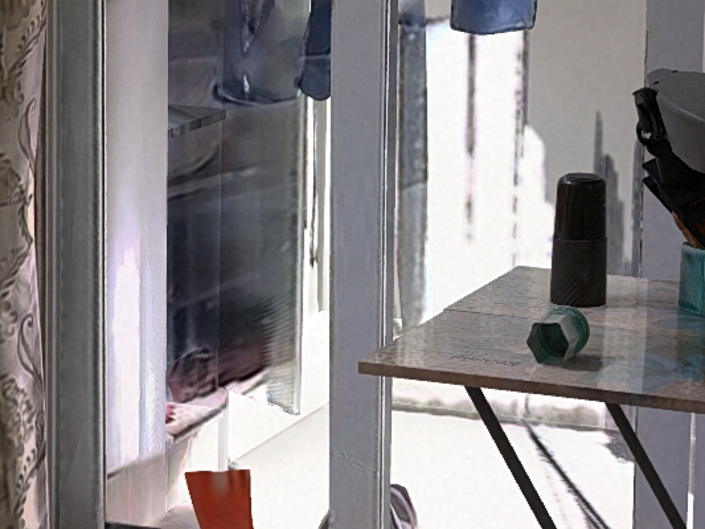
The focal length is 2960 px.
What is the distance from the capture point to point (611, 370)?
3.753 metres

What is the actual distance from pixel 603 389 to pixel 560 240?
48.3 cm

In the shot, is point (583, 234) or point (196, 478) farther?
point (583, 234)

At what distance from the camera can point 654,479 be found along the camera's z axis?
421.2 cm

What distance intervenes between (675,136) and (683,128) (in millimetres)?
41

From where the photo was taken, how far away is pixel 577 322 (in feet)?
12.430

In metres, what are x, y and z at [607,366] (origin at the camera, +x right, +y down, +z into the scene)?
(0.325, 0.131, 3.773)

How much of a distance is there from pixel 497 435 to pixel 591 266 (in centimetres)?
37.5

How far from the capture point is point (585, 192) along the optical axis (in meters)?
4.080

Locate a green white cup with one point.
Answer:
[554,347]

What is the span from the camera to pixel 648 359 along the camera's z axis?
12.536 ft

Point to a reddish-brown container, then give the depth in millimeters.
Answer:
(229, 509), 3446 millimeters

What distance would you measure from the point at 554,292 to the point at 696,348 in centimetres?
30.1

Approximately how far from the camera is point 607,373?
12.268 feet

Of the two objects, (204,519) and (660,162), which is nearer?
(204,519)

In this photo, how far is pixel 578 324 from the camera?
3788 mm

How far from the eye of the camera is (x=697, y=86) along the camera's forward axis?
3.657 m

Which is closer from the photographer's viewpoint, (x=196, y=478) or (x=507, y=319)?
(x=196, y=478)

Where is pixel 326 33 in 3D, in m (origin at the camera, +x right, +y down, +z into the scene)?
(-0.048, -0.419, 5.381)
